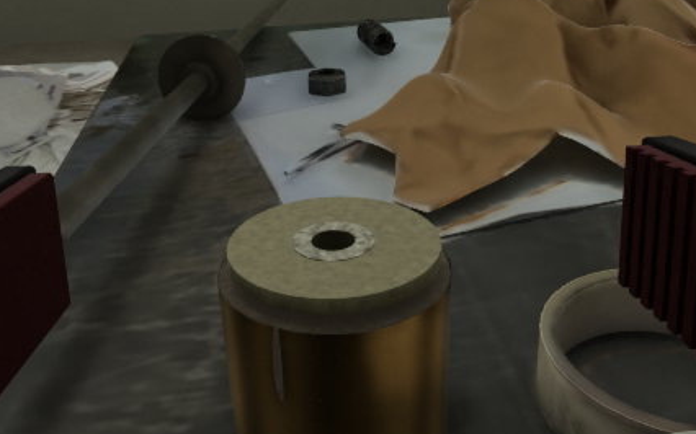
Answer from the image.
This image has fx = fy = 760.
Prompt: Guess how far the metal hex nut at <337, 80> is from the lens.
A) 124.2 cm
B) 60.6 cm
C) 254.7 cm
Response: B

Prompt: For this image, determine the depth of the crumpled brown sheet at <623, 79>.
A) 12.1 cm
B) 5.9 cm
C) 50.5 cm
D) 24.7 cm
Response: C

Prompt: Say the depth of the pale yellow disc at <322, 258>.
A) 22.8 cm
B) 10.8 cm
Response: A

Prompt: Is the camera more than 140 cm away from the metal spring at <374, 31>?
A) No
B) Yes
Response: A

